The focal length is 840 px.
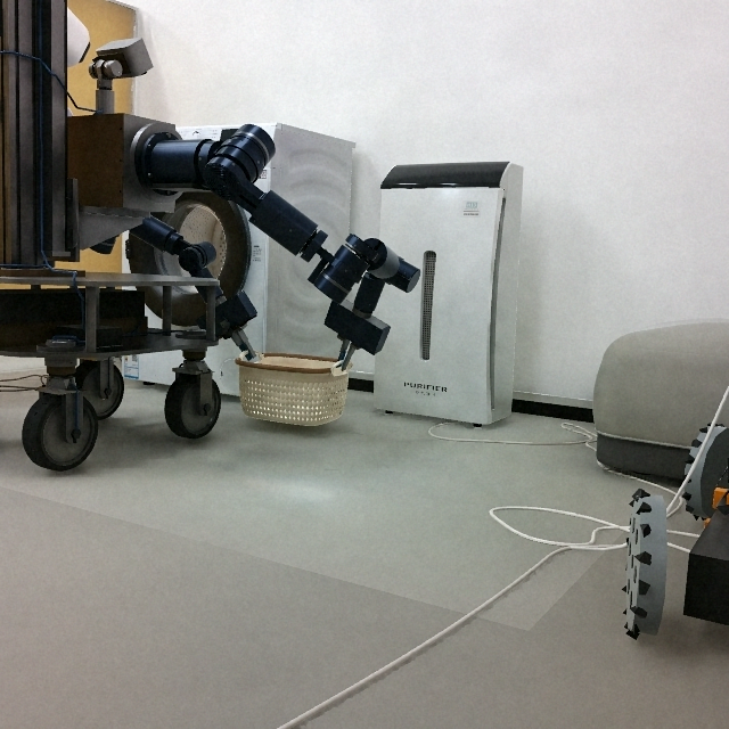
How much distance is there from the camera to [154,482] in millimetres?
1692

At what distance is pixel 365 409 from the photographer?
8.506 feet

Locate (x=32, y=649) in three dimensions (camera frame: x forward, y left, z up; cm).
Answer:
(97.7, 38.6, -33.2)

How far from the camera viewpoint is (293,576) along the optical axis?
1230mm

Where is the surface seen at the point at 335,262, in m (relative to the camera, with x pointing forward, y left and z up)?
(1.756, 0.061, 0.213)

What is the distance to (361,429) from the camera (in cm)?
228.6

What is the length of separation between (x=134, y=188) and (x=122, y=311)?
290 millimetres

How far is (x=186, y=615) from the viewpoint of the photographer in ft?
3.560

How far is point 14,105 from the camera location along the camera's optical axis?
1.709m

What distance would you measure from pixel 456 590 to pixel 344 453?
2.710ft

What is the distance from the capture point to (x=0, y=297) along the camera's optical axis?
5.531 feet

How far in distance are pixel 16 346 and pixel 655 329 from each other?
54.67 inches

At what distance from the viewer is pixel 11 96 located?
170.3 centimetres

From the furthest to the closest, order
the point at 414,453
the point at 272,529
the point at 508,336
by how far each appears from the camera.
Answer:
the point at 508,336 > the point at 414,453 > the point at 272,529

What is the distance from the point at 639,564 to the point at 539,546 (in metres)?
0.419

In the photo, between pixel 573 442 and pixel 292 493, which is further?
pixel 573 442

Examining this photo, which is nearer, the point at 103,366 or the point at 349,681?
the point at 349,681
